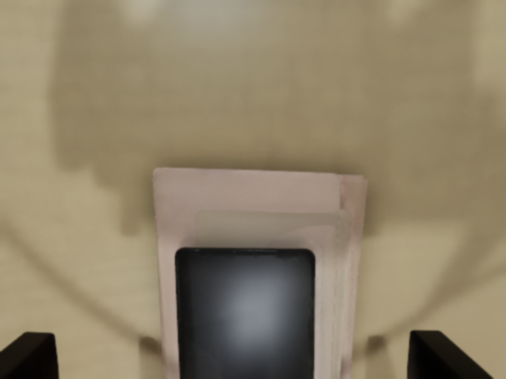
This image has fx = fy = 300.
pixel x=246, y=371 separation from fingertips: 3.4 cm
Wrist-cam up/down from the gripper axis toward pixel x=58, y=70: Up
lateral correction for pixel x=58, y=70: Left
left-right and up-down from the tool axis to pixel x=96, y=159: 5.7 cm to the left, 5.2 cm up
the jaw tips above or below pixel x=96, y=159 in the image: Below
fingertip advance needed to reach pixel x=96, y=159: 3.6 cm
